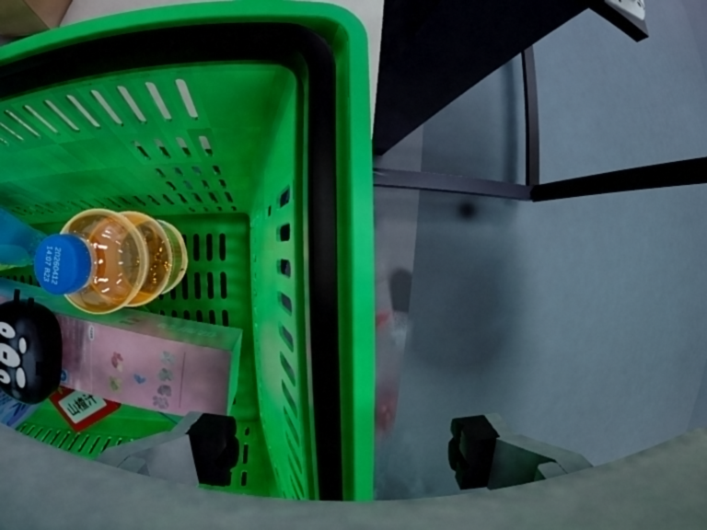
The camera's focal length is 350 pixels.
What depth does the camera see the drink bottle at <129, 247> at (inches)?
6.2 inches
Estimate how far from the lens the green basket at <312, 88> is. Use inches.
3.5 inches
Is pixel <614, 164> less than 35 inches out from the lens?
no
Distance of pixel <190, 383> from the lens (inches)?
7.5 inches
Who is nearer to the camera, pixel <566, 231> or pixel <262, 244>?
pixel <262, 244>
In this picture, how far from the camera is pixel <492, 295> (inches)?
44.5 inches
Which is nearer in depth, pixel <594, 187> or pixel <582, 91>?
pixel <594, 187>
